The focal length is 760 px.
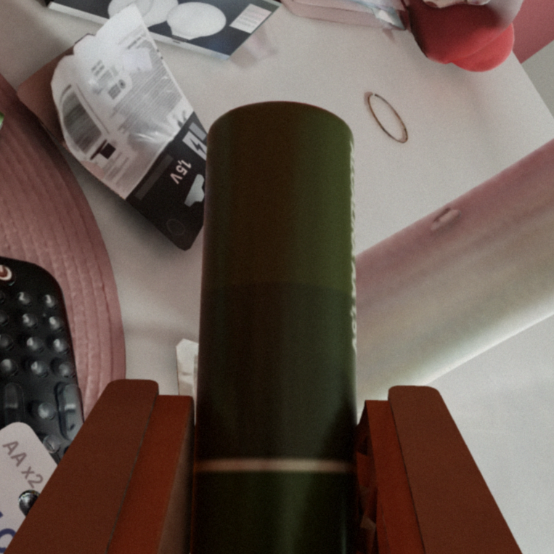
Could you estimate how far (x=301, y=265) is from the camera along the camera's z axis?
0.063 meters

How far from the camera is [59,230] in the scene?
37.9 centimetres

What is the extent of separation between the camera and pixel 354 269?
69 millimetres

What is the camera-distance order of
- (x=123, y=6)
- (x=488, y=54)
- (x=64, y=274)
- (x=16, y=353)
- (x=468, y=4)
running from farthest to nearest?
(x=488, y=54) > (x=468, y=4) > (x=123, y=6) > (x=64, y=274) > (x=16, y=353)

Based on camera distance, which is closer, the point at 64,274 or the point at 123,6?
the point at 64,274

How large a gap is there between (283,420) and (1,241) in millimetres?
320

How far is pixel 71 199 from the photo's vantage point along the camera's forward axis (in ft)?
1.295

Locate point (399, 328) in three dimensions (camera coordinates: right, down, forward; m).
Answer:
(0.066, 0.028, 0.406)

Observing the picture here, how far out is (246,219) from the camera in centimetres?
6.5

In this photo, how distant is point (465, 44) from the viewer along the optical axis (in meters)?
0.831

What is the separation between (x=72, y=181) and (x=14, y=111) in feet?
0.149

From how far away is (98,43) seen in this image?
1.358 ft

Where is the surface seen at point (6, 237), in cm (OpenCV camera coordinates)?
(-12.5, -1.8, 35.5)

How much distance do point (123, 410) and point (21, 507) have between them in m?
0.232

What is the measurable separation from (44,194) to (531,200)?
0.238 metres

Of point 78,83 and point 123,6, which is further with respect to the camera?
point 123,6

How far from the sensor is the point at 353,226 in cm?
6.9
